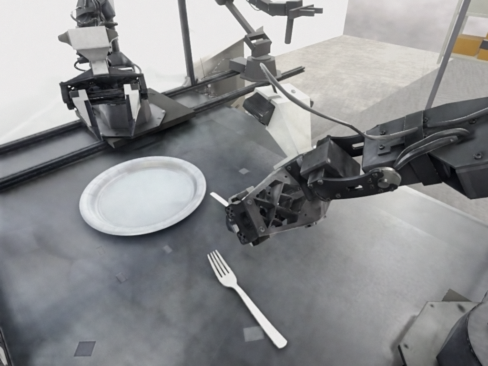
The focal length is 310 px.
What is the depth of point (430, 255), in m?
0.55
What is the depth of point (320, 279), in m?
0.52
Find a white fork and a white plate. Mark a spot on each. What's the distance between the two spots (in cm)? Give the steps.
White fork: at (280, 342), depth ≈ 43.3 cm
White plate: at (126, 195), depth ≈ 69.7 cm
Offset across the image ≈ 36.7 cm
Depth offset = 69.7 - 43.3 = 26.4 cm
Distance = √(offset across the image² + depth offset²) = √(36.7² + 26.4²) = 45.2 cm
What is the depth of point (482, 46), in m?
0.64
